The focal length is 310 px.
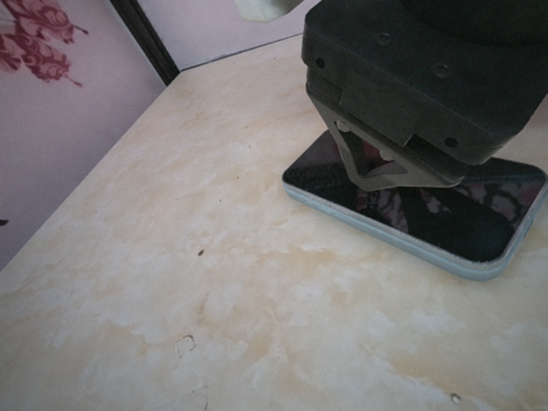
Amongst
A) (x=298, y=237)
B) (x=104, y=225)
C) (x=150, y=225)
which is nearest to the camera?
(x=298, y=237)

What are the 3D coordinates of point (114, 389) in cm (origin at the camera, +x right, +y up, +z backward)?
(-9.7, -11.2, -18.7)

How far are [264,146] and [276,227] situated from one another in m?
0.11

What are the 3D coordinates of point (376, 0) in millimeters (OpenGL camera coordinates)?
(31, 62, -92)

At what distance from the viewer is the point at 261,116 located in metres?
0.35

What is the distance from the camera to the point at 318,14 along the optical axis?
0.09 m

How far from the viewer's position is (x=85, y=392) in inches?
7.59

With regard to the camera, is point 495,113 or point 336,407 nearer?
point 495,113

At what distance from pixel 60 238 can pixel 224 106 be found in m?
0.25

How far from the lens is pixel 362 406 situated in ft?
0.44

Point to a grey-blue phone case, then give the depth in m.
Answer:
(424, 253), 0.161 m

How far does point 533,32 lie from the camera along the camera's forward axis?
3.16 inches

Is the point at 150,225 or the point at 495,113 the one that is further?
the point at 150,225

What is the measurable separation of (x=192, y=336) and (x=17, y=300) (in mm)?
215

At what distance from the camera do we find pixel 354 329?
15.7cm

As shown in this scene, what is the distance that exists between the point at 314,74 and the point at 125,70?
0.58m

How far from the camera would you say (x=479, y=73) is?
0.264 feet

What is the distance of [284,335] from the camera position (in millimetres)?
169
